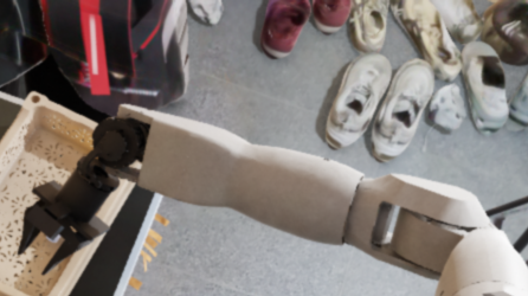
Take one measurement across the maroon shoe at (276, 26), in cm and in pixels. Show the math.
Real size ≈ 9.3 cm
Opposite edges: (264, 23), (300, 32)
Apparent size = sqrt((300 - 264)^2 + (32 - 23)^2) = 37 px
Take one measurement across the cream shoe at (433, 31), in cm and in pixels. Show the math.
Real size ≈ 9.1 cm
Opposite edges: (415, 44), (445, 24)
Apparent size = sqrt((445 - 415)^2 + (44 - 24)^2) = 36 px
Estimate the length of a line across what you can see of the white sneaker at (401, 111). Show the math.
Real size ≈ 9.7 cm
Opposite edges: (382, 103), (418, 119)
Apparent size = sqrt((418 - 382)^2 + (119 - 103)^2) = 39 px
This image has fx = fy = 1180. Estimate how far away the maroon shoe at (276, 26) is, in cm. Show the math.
Depth = focal length * real size / apparent size = 1180 * 9.3 / 37 = 296.6 cm
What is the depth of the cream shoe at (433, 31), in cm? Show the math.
Depth = focal length * real size / apparent size = 1180 * 9.1 / 36 = 298.3 cm
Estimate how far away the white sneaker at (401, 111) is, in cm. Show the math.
Depth = focal length * real size / apparent size = 1180 * 9.7 / 39 = 293.5 cm
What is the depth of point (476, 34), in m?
3.079
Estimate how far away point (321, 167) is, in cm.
147.3
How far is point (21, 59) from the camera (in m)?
2.241
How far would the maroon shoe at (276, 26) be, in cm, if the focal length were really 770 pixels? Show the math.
Depth = focal length * real size / apparent size = 770 * 9.3 / 37 = 193.5 cm
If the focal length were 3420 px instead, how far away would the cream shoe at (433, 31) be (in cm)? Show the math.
Depth = focal length * real size / apparent size = 3420 * 9.1 / 36 = 864.5 cm
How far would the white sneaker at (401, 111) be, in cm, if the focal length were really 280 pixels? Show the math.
Depth = focal length * real size / apparent size = 280 * 9.7 / 39 = 69.6 cm
